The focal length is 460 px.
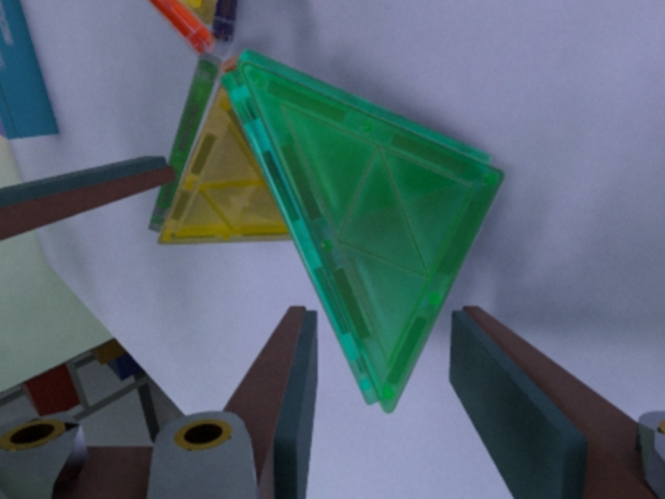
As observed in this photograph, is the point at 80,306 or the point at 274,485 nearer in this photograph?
the point at 274,485

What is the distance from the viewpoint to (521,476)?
7.1 centimetres

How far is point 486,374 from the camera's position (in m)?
0.09

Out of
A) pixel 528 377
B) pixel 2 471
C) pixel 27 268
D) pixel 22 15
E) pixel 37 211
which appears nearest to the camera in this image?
pixel 2 471

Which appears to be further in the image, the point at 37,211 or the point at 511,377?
the point at 37,211

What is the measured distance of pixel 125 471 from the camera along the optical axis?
0.05m

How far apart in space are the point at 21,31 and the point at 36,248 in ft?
1.09

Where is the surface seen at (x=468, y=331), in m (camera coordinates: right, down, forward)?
(0.030, 0.018, 0.101)

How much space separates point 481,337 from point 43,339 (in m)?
0.68

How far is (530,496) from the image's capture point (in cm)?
6.8

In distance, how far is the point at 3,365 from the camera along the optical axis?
23.57 inches

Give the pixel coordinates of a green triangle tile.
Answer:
(402, 242)

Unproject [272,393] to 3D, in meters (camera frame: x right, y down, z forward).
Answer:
(-0.009, 0.022, 0.069)

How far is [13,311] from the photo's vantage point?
583mm

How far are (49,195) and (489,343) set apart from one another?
0.364 feet

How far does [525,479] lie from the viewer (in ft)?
0.23

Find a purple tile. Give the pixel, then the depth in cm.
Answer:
[225, 15], 12.2 cm

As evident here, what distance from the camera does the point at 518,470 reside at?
0.07 m

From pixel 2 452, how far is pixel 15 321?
0.66 metres
